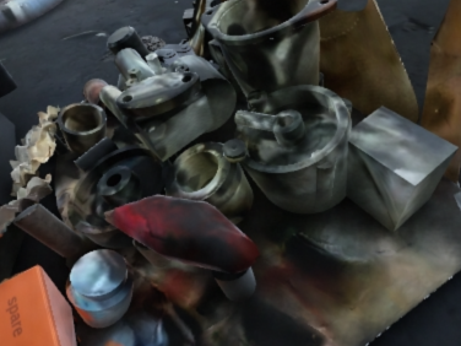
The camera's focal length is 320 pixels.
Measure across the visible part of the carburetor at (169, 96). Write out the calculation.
True size ≈ 7.6 cm
Endpoints: (120, 50), (206, 132)
Size in pixels = √((206 - 120)² + (132 - 50)²) = 119 px
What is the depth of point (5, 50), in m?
0.38
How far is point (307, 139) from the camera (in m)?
0.16
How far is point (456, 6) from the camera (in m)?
0.18
